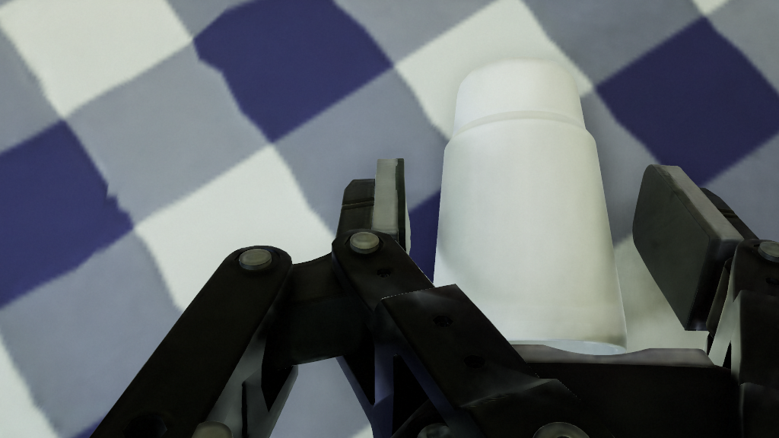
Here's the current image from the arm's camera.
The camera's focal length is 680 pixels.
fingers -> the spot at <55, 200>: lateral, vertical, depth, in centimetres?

Looks like 12.5 centimeters to the left, 1.2 centimeters down and 1.4 centimeters forward.

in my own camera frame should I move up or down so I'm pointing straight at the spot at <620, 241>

Down in the wrist-cam view.

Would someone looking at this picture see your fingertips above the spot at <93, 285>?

Yes.

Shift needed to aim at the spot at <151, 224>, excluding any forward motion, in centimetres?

Shift 9.8 centimeters to the left and 1.7 centimeters down.

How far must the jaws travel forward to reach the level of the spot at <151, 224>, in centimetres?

1.0 centimeters in the pointing direction.

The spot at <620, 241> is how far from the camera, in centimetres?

I'd estimate 18.7 centimeters.

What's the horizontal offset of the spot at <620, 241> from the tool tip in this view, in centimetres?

Something like 3.2 centimeters to the right.

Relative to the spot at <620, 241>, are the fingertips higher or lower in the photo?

In the photo, the fingertips appear higher than the spot at <620, 241>.

